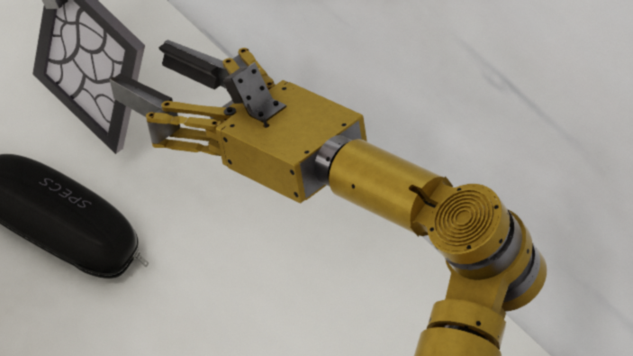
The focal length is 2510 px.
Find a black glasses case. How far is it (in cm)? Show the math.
Pixel: (50, 214)
Endpoints: (40, 247), (78, 182)
Span in the image = √((78 - 40)² + (247 - 182)²) = 75 px
Physical span ≈ 7.1 cm
Distance from the camera = focal length × physical span / span in the image = 2510 × 7.1 / 75 = 237.6 cm
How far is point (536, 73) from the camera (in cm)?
206.1
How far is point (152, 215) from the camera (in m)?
2.35
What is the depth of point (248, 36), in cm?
239.4
